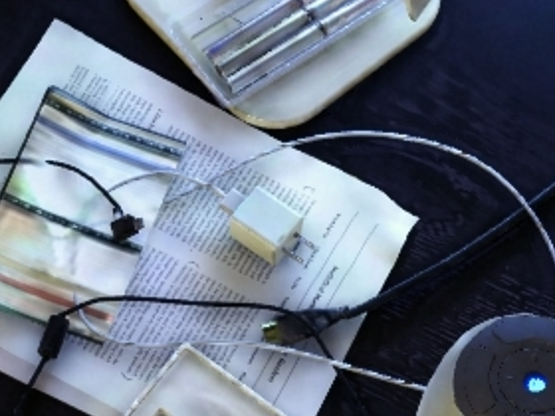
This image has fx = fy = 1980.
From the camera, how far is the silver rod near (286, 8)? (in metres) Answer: 1.32 meters
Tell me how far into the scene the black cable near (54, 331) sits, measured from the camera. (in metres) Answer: 1.24 meters
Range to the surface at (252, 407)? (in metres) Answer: 1.22 meters
